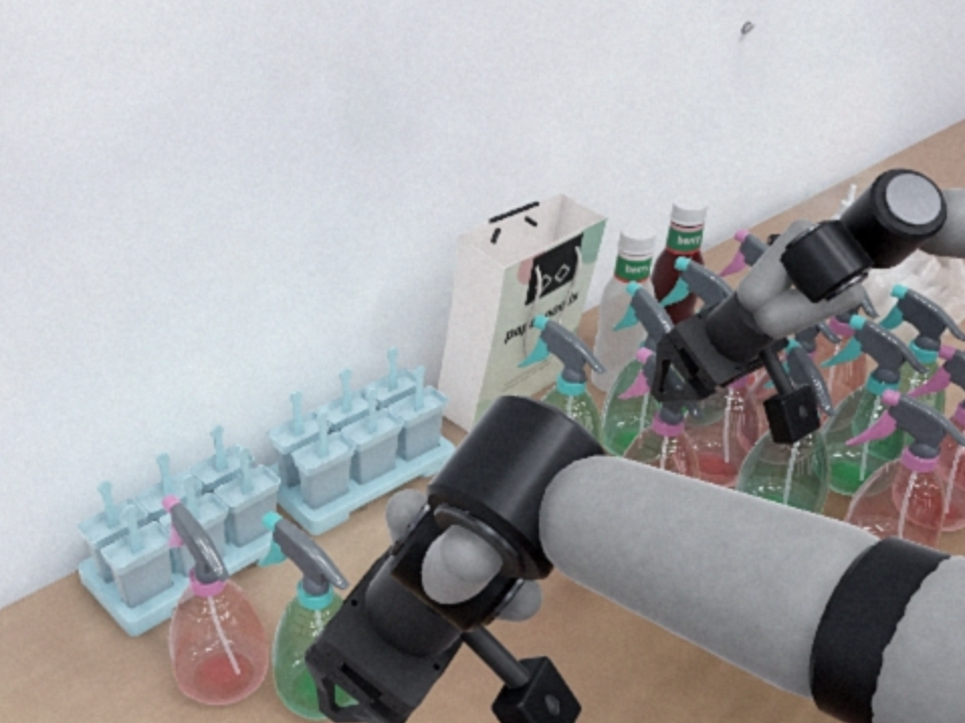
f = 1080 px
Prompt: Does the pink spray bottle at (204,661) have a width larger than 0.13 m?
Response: no

